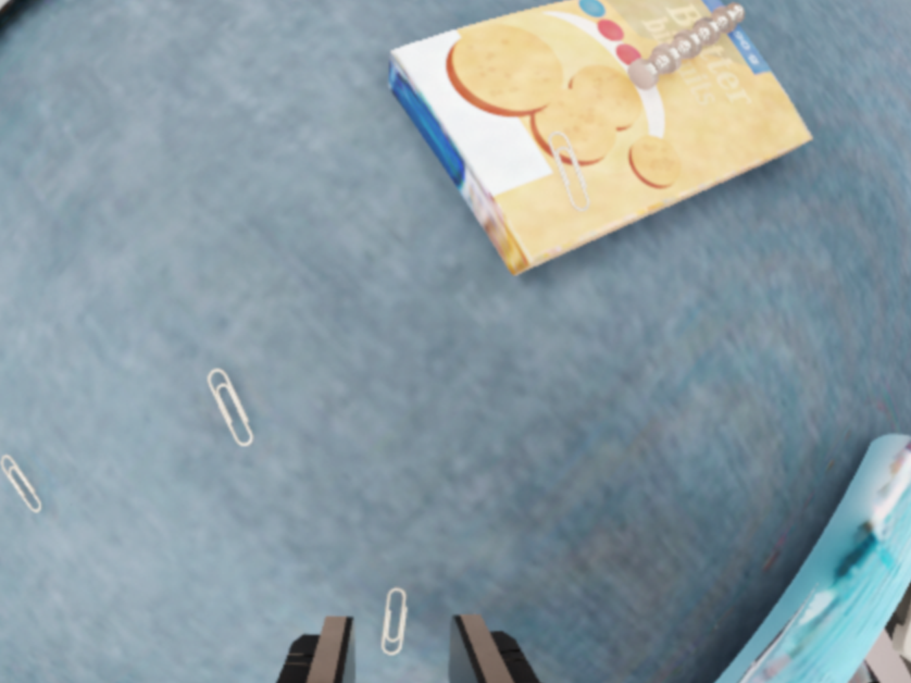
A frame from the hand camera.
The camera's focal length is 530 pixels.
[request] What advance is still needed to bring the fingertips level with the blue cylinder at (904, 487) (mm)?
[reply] ~30 mm
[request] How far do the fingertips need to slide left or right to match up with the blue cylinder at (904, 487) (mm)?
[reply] right by 217 mm
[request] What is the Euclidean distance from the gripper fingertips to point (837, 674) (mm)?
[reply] ~185 mm
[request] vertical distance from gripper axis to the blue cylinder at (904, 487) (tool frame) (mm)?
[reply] up by 17 mm
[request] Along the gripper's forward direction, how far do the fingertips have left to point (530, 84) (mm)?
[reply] ~45 mm
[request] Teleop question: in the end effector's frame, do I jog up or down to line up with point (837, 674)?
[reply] down
